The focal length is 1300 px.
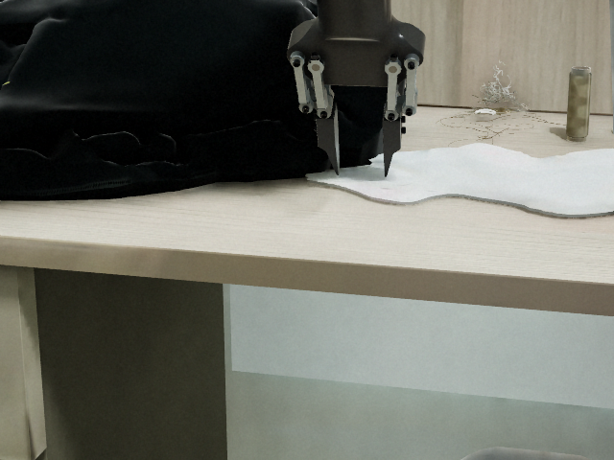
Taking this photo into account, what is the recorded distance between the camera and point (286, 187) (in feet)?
3.130

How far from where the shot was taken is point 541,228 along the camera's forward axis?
85.4cm

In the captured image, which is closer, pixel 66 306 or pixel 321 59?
pixel 321 59

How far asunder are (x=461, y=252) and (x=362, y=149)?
19.7 cm

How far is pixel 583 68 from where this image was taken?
107.7 centimetres

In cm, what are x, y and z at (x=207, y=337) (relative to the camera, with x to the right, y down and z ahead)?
(-9.8, 10.7, 128.4)

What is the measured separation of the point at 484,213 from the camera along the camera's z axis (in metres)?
0.889

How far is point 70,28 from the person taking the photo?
1016 mm

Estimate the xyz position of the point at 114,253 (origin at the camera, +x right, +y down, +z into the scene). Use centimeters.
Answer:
(-12.3, 1.5, 82.8)

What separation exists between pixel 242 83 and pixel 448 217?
19.7 cm

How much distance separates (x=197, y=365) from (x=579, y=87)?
1.496 feet

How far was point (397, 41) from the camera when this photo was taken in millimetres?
862

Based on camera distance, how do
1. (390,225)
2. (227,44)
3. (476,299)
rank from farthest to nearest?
(227,44), (390,225), (476,299)

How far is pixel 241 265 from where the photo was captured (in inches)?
31.81

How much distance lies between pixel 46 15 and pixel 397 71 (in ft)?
1.056

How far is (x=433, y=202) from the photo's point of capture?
2.998 ft

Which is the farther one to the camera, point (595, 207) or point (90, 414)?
point (90, 414)
